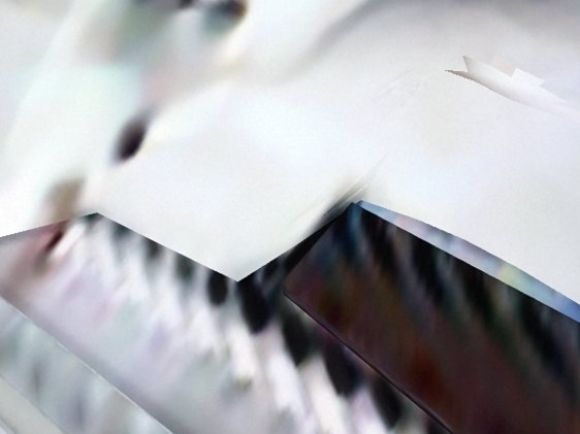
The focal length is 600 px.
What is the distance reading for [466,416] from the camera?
0.143m

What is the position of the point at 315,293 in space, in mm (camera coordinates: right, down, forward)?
(7, 22, 168)

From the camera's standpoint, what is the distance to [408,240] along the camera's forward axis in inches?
6.92

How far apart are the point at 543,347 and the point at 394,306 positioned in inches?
1.54

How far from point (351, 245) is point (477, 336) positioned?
0.144 ft

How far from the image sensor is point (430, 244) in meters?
0.174

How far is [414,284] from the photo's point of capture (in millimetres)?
167

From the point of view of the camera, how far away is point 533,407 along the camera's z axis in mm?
143

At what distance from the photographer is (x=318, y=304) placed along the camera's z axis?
165 millimetres

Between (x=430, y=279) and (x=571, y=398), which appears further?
(x=430, y=279)

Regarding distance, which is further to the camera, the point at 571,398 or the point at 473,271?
the point at 473,271

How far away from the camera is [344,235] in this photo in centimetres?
17.9

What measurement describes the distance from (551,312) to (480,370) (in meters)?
0.026

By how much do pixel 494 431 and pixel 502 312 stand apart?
32 millimetres

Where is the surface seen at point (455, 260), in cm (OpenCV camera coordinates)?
(4.7, 1.3, 17.0)

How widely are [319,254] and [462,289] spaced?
4.2 centimetres

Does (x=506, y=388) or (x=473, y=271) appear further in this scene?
(x=473, y=271)

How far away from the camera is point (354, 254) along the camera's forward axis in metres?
0.174

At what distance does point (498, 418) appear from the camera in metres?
0.142

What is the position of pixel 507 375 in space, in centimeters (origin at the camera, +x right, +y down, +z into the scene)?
(5.5, 4.0, 14.8)
